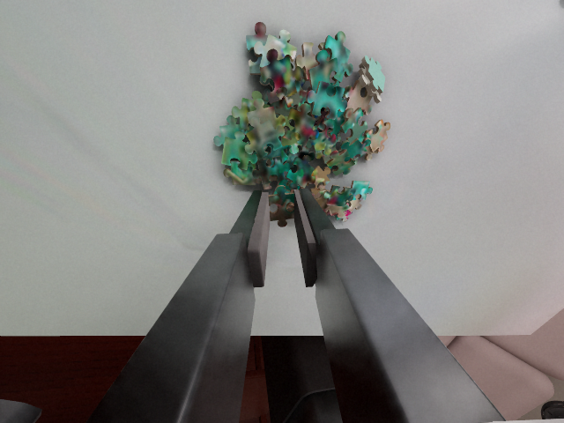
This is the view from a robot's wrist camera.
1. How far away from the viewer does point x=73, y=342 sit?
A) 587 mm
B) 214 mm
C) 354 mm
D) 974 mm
D
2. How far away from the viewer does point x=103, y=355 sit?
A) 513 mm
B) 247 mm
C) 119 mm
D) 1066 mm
D
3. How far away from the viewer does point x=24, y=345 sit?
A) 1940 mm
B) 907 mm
B
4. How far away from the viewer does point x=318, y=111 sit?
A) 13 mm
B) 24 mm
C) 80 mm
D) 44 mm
C
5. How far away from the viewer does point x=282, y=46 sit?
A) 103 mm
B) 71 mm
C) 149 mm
B
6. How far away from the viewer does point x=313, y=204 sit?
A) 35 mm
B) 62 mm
B
